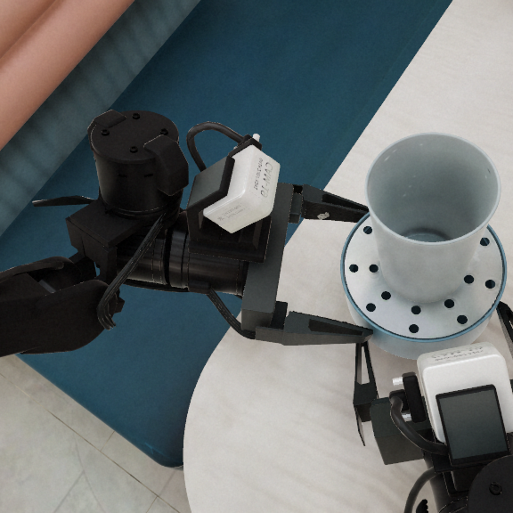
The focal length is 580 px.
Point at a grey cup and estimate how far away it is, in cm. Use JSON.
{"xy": [437, 204], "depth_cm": 40.1}
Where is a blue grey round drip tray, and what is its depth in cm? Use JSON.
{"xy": [378, 336], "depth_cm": 42.1}
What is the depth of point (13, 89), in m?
0.875
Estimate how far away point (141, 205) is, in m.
0.391
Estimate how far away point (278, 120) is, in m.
1.021
